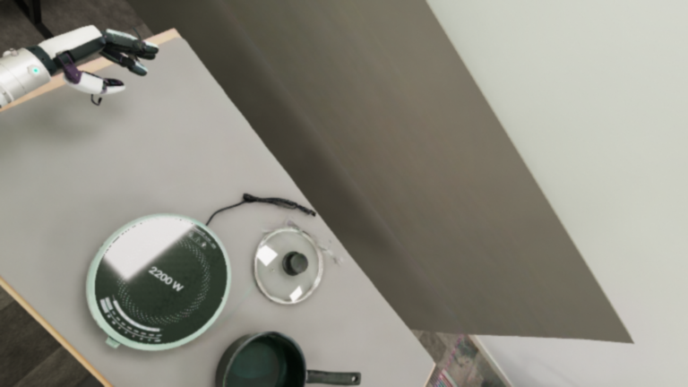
Prompt: Let me know whether the dark soup pot at (240, 367) is farther from the camera than 470 millimetres. (Y/N)
Response: Y

Prompt: Does the gap between the lens and the clear glass pot lid at (288, 264) exceed 500 millimetres? (Y/N)
Response: Y

Prompt: Depth-wise, which is further back, the spot at (328, 1) or the spot at (77, 155)?
Response: the spot at (328, 1)

Prompt: How far is the dark soup pot at (240, 367) located from the clear glass pot lid at (288, 264)? Write numbers in words.
Response: two hundred fifty-three millimetres

Prompt: How far does the spot at (177, 10) lie from the point of view of this shot? Write numbers in words.
Response: one thousand four hundred ninety-eight millimetres

Prompt: Can you tell me which is farther away, the induction stove at (141, 292) or the spot at (378, 32)?
Response: the spot at (378, 32)

